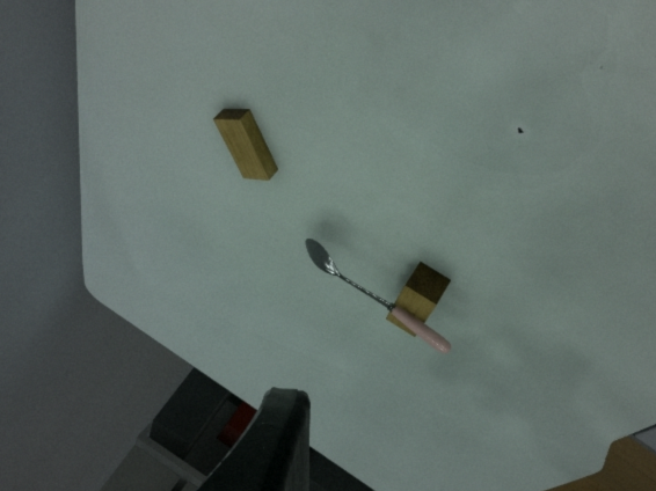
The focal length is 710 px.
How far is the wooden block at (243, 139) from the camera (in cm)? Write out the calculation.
Physical span ≈ 6.1 cm
Edges: (228, 108), (264, 180)
Apparent span = √((264 - 228)² + (180 - 108)²) = 80 px
Distance from the camera = focal length × physical span / apparent span = 710 × 6.1 / 80 = 54.1 cm
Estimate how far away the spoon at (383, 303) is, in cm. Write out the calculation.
Physical span ≈ 14.2 cm
Edges: (306, 245), (448, 353)
Apparent span = √((448 - 306)² + (353 - 245)²) = 178 px
Distance from the camera = focal length × physical span / apparent span = 710 × 14.2 / 178 = 56.6 cm
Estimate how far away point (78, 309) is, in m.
1.031
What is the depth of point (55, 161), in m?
0.694
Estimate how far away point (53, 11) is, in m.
0.545
